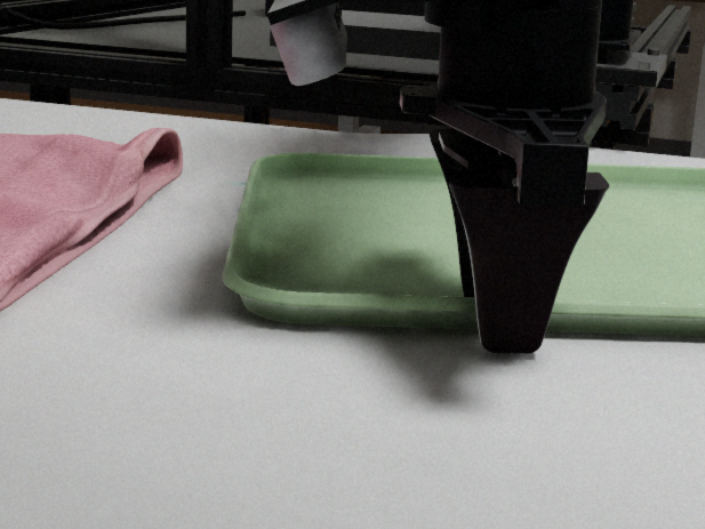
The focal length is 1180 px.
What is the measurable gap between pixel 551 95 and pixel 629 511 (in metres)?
0.146

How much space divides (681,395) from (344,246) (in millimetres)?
199

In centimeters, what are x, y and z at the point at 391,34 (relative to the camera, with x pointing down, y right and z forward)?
(-16.9, 2.9, 86.3)

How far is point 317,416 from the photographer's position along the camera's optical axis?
382 millimetres

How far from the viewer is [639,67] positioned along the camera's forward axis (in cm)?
80.1

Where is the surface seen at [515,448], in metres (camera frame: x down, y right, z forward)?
(0.057, 0.051, 0.366)

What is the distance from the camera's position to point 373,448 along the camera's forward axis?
362 mm

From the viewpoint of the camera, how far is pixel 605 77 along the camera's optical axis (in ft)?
2.644

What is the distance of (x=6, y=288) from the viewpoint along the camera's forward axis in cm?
47.1

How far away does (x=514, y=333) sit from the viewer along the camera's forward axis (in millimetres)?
434

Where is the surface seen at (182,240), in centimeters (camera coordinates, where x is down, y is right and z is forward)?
(-1.2, -8.2, 56.7)

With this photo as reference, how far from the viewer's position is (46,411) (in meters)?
0.377

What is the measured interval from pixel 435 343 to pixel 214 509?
149mm

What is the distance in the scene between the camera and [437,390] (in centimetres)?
40.7

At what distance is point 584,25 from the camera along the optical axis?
1.316 ft

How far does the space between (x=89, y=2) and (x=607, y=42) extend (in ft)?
2.178

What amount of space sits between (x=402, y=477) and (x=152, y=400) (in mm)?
93

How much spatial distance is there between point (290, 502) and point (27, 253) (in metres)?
0.209
